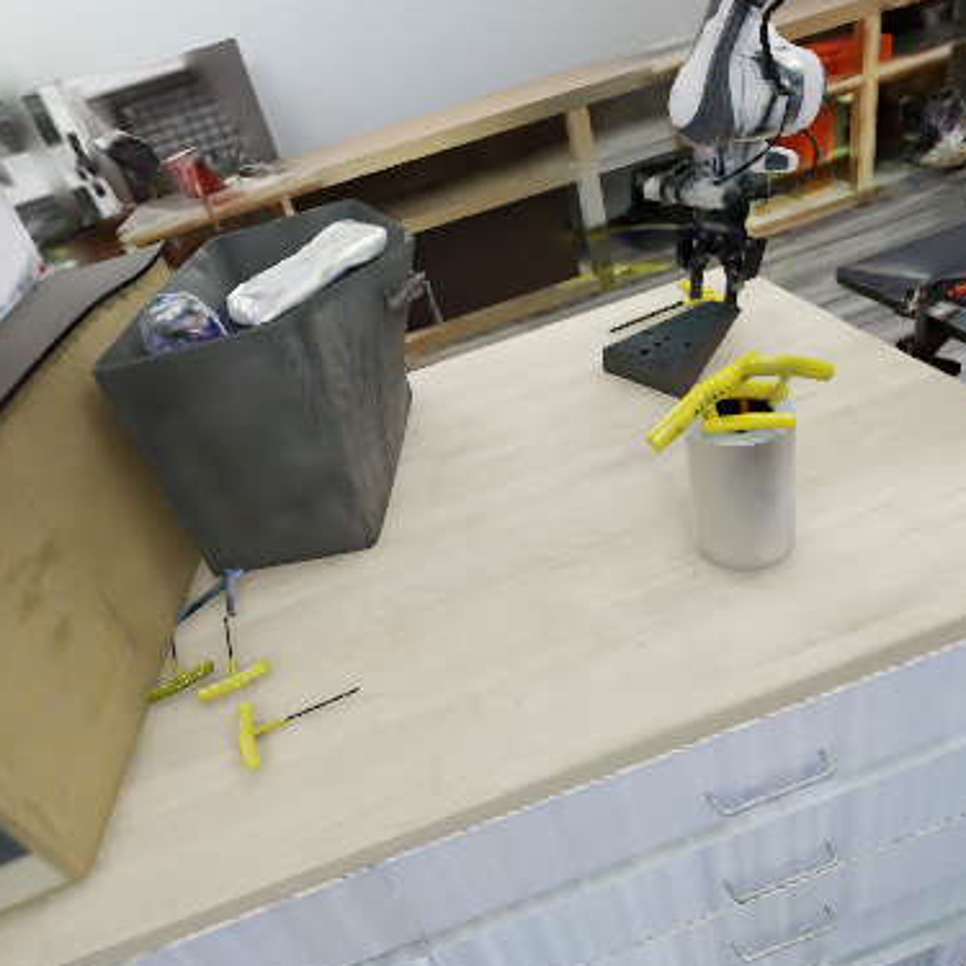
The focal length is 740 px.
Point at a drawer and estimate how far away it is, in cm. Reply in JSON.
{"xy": [622, 905], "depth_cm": 74.4}
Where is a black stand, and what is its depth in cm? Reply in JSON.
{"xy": [658, 359], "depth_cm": 102.3}
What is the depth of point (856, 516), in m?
0.76
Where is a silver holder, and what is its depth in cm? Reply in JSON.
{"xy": [732, 513], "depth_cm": 70.0}
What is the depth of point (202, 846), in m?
0.64
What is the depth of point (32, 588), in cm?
66.5
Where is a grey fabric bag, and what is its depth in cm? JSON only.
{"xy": [297, 470], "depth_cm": 85.5}
